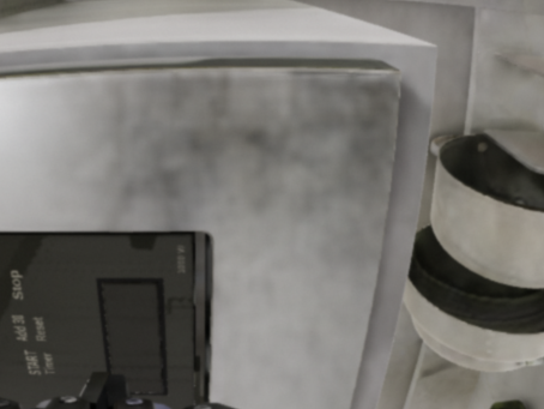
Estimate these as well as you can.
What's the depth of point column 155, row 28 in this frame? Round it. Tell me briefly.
Point column 155, row 28 sits 11 inches from the camera.
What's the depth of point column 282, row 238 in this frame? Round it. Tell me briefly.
Point column 282, row 238 sits 9 inches from the camera.
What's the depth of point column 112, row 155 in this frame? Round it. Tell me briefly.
Point column 112, row 155 sits 8 inches from the camera.
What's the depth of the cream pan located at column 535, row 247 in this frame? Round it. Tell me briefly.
The cream pan located at column 535, row 247 sits 25 inches from the camera.
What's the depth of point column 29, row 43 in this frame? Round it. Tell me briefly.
Point column 29, row 43 sits 9 inches from the camera.
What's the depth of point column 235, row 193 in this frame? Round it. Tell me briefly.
Point column 235, row 193 sits 9 inches from the camera.
